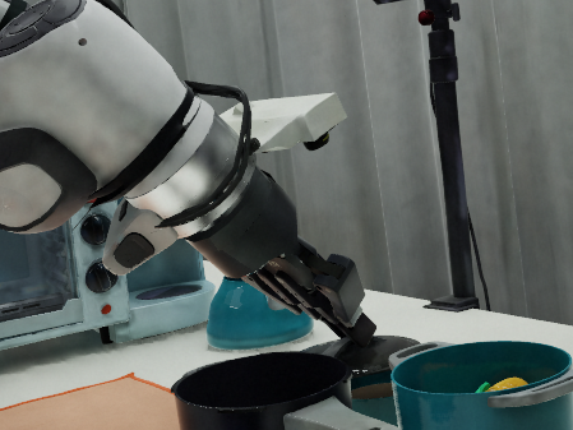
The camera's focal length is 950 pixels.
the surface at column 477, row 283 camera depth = 1.32 m
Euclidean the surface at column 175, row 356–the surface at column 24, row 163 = 0.49 m
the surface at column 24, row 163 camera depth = 0.63 m
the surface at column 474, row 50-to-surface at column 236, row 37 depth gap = 0.87 m
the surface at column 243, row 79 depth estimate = 2.12 m
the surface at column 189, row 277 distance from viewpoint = 1.31 m
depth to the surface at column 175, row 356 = 1.09 m
